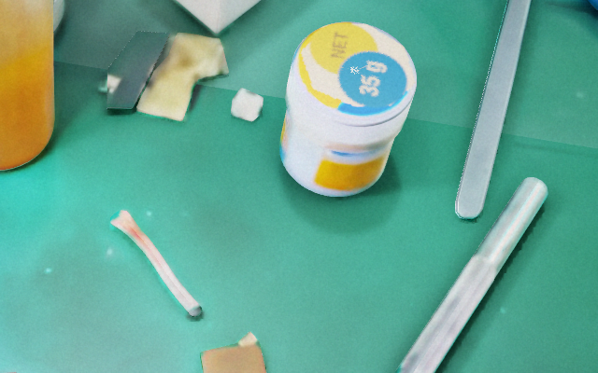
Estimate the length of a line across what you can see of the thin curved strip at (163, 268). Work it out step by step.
Real size ≈ 3.5 cm
Endpoints: (114, 212), (201, 313)
Size in the image = √((201 − 114)² + (313 − 212)²) = 133 px
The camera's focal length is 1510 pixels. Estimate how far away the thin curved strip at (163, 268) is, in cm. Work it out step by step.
Distance from the camera = focal length × real size / size in the image = 1510 × 3.5 / 133 = 39.7 cm
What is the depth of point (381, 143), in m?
0.372
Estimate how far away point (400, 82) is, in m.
0.368
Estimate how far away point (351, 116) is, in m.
0.361
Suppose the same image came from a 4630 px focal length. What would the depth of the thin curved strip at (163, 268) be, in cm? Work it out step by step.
Distance from the camera = focal length × real size / size in the image = 4630 × 3.5 / 133 = 121.8 cm
